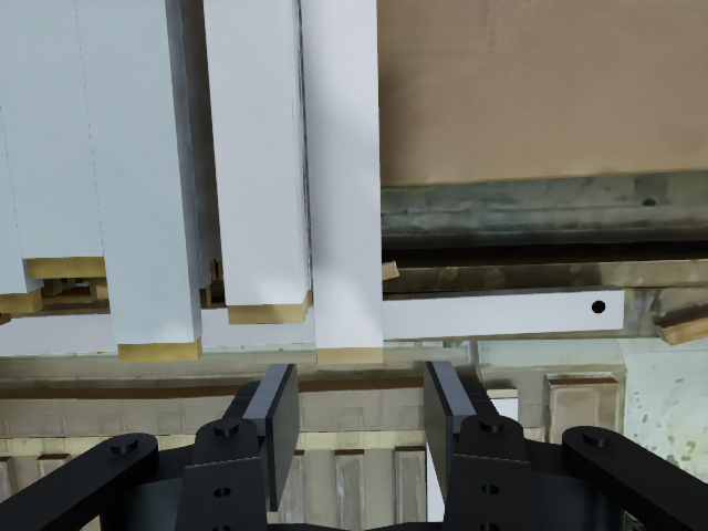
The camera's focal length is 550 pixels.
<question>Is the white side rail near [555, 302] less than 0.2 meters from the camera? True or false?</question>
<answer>false</answer>
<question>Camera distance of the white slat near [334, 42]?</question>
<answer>0.166 meters</answer>
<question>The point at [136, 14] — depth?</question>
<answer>0.148 meters</answer>
